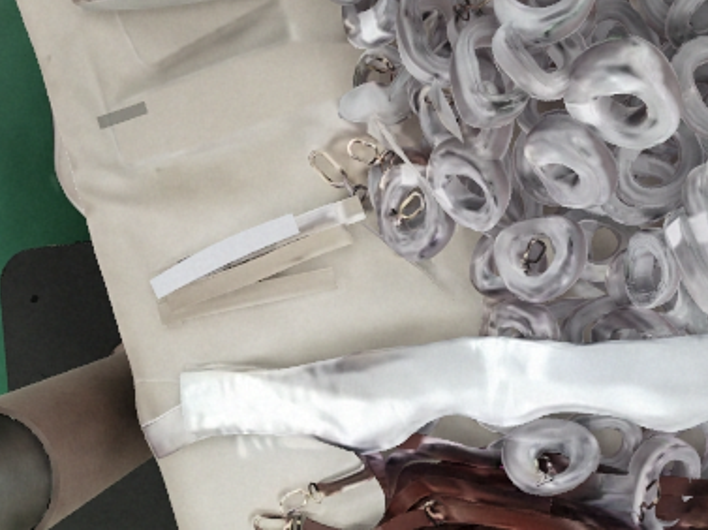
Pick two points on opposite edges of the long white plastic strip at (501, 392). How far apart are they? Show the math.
Actual size ≈ 9.0 cm
Endpoints: (497, 336), (504, 426)
Size in pixels = √((504 − 497)² + (426 − 336)²) = 90 px
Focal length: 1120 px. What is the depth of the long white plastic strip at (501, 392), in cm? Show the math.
Depth = focal length × actual size / size in pixels = 1120 × 9.0 / 90 = 112.0 cm
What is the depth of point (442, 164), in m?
1.039
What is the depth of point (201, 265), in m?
1.201
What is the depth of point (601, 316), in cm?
112.4
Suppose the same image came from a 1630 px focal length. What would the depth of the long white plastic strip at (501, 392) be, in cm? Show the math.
Depth = focal length × actual size / size in pixels = 1630 × 9.0 / 90 = 163.0 cm
